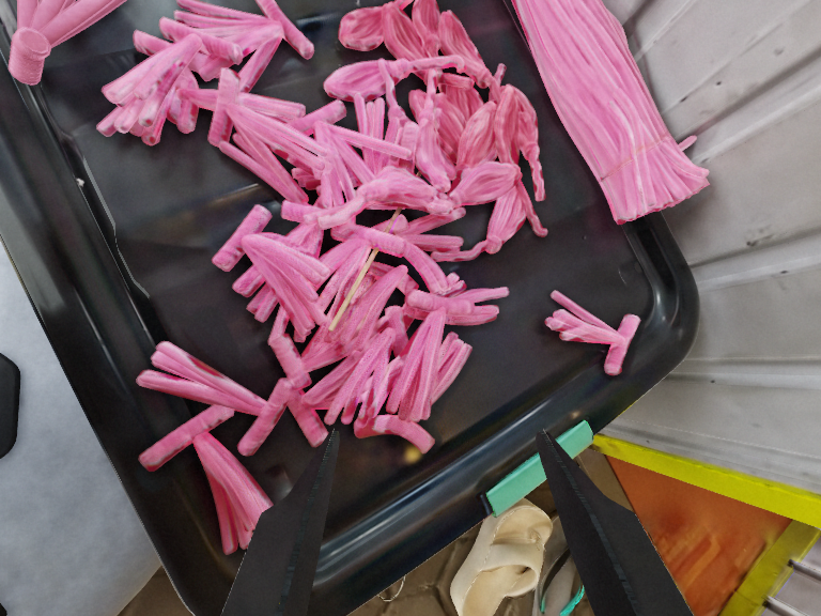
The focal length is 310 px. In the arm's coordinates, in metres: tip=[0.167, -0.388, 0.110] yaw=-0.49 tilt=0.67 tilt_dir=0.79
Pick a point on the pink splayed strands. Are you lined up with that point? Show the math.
Pink splayed strands: pixel (204, 388)
Spot straight below the gripper: (397, 395)
Error right in the image ≈ -0.122 m
Error up in the image ≈ 0.005 m
Image right, in the arm's axes = (cos(yaw), sin(yaw)) = (cos(-0.49), sin(-0.49)) = (0.882, -0.471)
Image up, in the arm's axes = (-sin(yaw), cos(yaw)) = (0.471, 0.882)
Move = error right × image right + error up × image up = -0.122 × (0.882, -0.471) + 0.005 × (0.471, 0.882) = (-0.105, 0.062) m
New position = tip + move = (0.167, -0.388) + (-0.105, 0.062) = (0.062, -0.326) m
Length of the move = √((-0.105)² + 0.062²) = 0.122 m
Lined up (within 0.02 m)? 0.122 ≥ 0.02, so no
